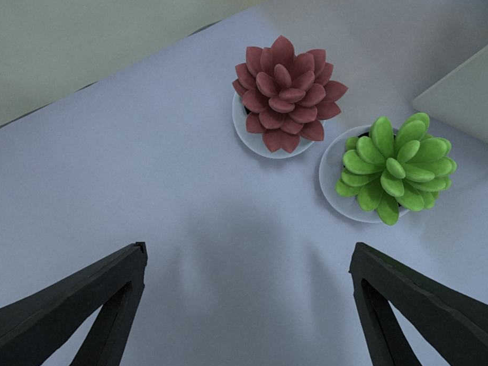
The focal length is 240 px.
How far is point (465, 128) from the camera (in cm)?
18.5
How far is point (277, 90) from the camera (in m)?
0.128
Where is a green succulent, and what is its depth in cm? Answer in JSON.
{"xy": [378, 176], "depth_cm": 13.7}
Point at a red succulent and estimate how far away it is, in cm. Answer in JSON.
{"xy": [266, 103], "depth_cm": 13.6}
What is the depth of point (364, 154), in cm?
12.2
